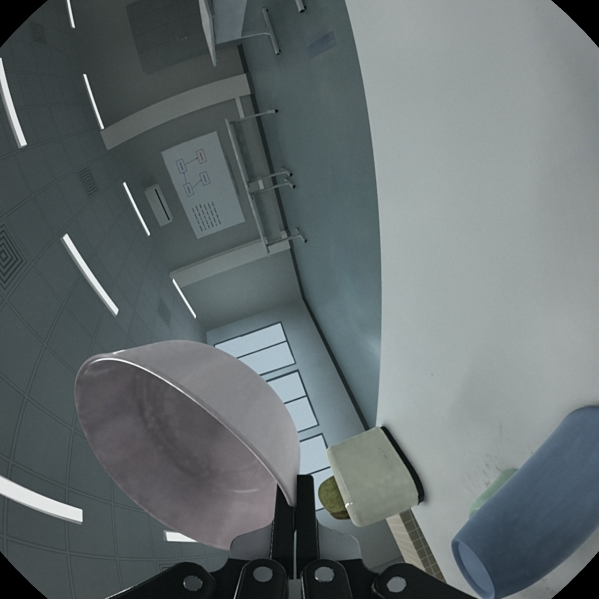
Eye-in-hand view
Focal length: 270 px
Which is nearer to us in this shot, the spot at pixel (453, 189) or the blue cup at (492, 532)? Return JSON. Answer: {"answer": "blue cup at (492, 532)"}
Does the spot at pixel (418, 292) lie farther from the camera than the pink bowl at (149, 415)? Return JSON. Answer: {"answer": true}
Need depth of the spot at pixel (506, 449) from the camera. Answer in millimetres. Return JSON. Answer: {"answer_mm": 172}
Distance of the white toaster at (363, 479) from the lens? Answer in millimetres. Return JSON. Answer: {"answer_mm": 471}
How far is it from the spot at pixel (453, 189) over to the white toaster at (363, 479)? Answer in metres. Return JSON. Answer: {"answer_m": 0.555}
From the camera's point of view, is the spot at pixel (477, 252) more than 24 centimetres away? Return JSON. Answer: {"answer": false}
